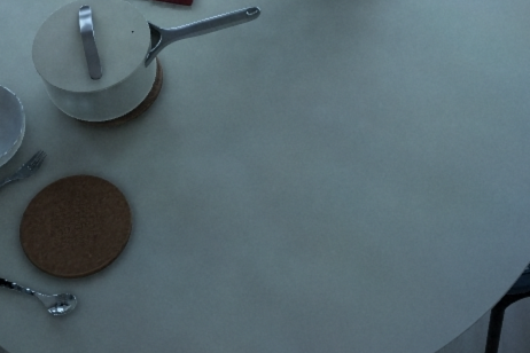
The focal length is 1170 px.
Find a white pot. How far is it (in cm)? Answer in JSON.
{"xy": [162, 37], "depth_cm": 195.2}
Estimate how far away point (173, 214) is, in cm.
187.8
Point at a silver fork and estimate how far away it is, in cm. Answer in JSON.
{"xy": [23, 171], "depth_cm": 197.2}
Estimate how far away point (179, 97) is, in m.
2.011
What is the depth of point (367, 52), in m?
2.003
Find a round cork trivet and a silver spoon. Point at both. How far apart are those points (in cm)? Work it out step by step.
Round cork trivet: at (93, 221), depth ≈ 188.3 cm
Silver spoon: at (60, 305), depth ≈ 181.4 cm
Gap across the image ≈ 13.1 cm
Depth gap = 188.3 − 181.4 = 6.9 cm
Distance = √(gap across the image² + depth gap²) = √(13.1² + 6.9²) = 14.8 cm
